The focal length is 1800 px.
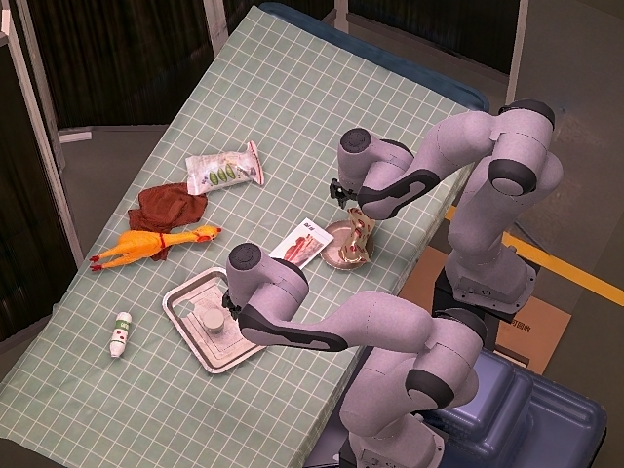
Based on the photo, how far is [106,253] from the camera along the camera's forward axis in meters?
4.380

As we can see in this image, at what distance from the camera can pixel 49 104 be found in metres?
5.067

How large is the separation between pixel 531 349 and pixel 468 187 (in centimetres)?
111.7

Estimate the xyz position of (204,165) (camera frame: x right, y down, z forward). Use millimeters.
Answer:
(-272, -173, 4531)

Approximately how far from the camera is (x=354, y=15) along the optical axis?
5389mm

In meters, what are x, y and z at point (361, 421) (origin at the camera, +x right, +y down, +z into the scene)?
(0.105, 0.401, 3.839)

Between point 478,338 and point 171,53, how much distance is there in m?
1.641

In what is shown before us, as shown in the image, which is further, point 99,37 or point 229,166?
point 99,37

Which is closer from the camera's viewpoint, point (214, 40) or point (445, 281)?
point (445, 281)

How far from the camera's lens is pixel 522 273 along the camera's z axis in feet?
14.222

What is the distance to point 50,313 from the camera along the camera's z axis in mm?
4945

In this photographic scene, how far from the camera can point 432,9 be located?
5.207m

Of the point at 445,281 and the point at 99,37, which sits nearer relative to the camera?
the point at 445,281

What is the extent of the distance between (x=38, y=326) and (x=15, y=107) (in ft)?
3.334

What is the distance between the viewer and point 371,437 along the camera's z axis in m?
4.068

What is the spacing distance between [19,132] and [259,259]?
2.533ft

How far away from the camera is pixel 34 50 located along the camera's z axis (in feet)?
15.746
